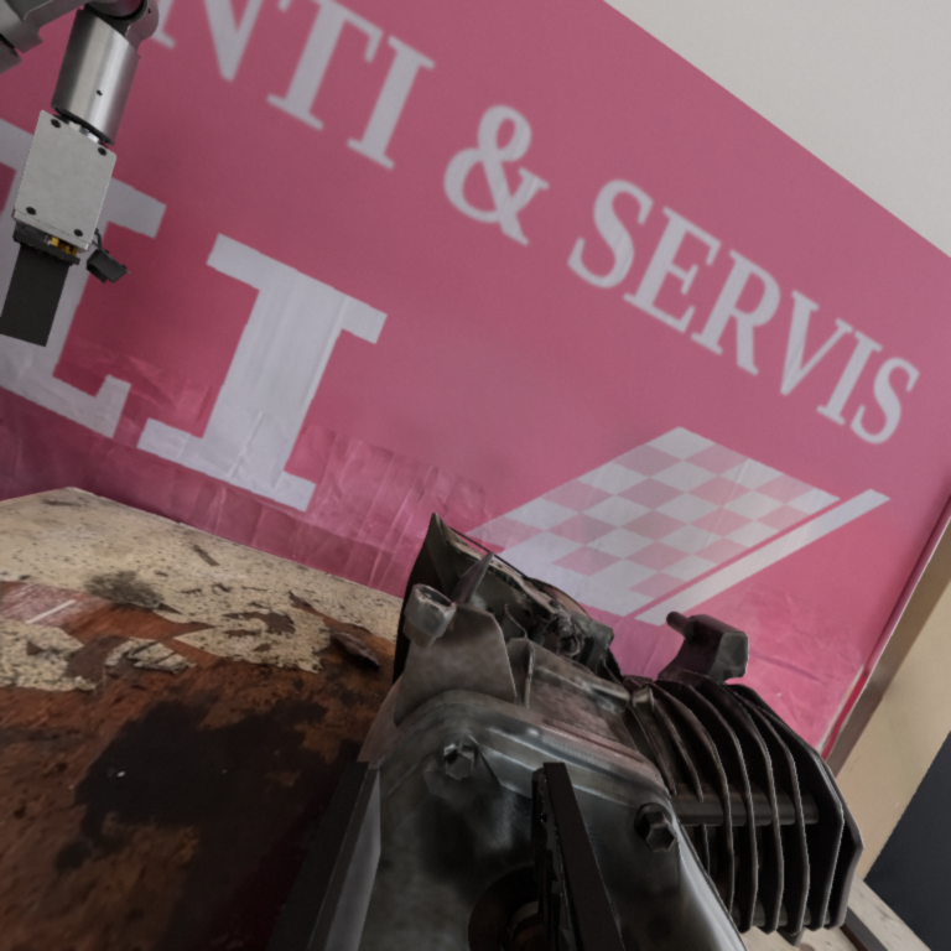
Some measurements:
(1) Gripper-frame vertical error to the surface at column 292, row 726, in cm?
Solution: down 11.5
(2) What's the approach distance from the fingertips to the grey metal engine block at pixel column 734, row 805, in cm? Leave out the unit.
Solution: 5.4
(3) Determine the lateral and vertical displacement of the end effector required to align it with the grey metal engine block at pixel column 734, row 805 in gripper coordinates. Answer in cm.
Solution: right 12.0, then down 5.1
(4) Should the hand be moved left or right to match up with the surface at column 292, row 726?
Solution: left
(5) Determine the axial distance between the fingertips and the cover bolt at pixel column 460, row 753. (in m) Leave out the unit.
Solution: 0.028
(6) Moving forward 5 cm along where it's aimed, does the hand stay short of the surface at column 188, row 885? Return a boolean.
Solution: True
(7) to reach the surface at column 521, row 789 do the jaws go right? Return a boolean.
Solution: True
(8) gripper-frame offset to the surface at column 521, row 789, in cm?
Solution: right 2.3, then down 1.9, then forward 2.8
